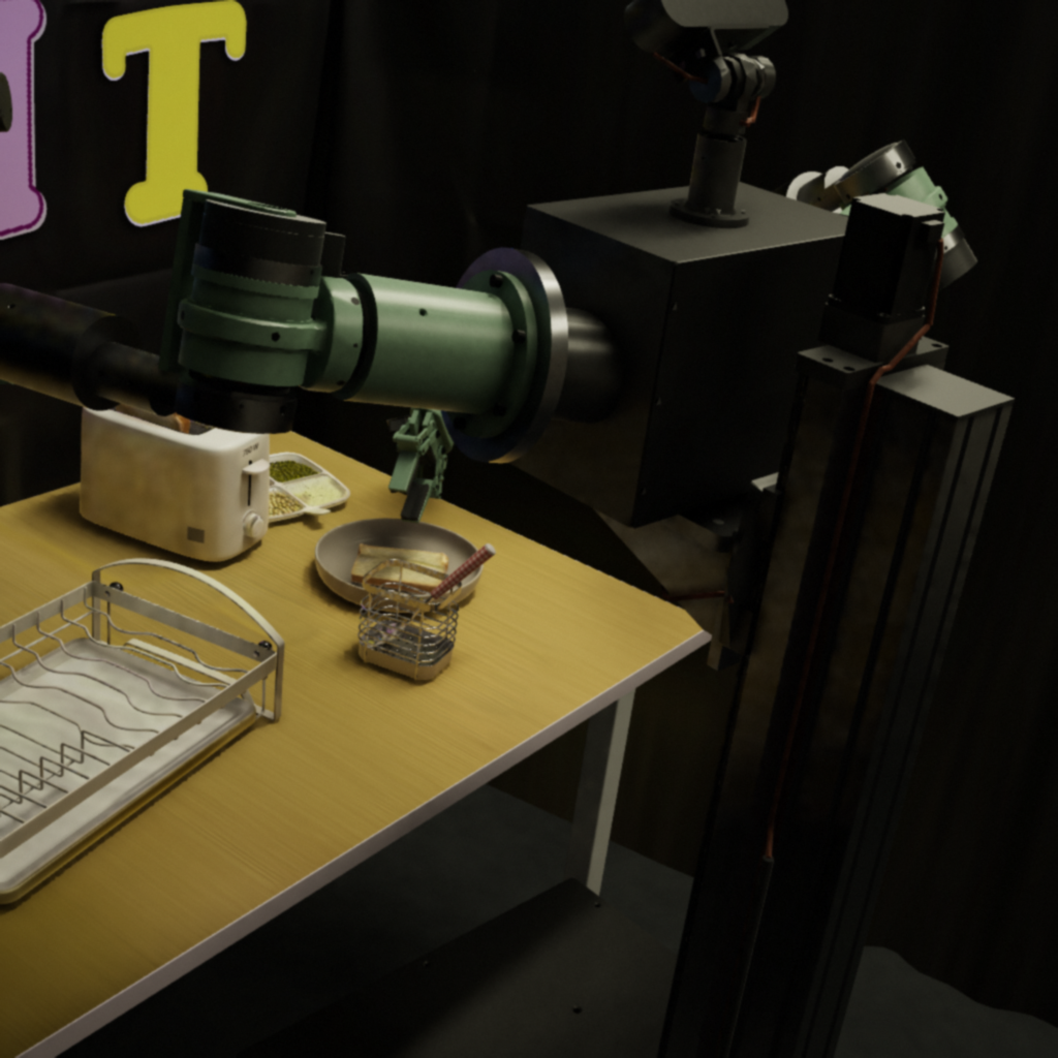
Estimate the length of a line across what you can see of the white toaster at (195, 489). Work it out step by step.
True size ≈ 23.7 cm
Edge pixels: (80, 470), (268, 502)
Size in the image = √((268 − 80)² + (502 − 470)²) = 191 px
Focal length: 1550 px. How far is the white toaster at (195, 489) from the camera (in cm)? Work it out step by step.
Distance = focal length × true size ÷ size in the image = 1550 × 23.7 ÷ 191 = 192.3 cm
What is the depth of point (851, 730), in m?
1.264
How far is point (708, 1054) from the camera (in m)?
1.459
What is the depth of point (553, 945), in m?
1.917
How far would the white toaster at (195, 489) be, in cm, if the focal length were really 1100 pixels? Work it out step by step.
Distance = focal length × true size ÷ size in the image = 1100 × 23.7 ÷ 191 = 136.5 cm
